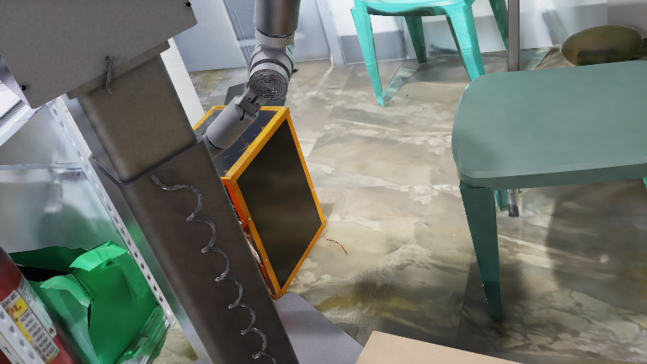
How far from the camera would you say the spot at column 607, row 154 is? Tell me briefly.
1.31 meters.
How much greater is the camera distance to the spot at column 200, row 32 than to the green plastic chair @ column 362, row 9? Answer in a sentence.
My estimate is 0.80 meters.
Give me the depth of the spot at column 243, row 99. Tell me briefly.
Close to 1.33 meters.
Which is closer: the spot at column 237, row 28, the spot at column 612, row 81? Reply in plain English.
The spot at column 612, row 81, by the look of it.
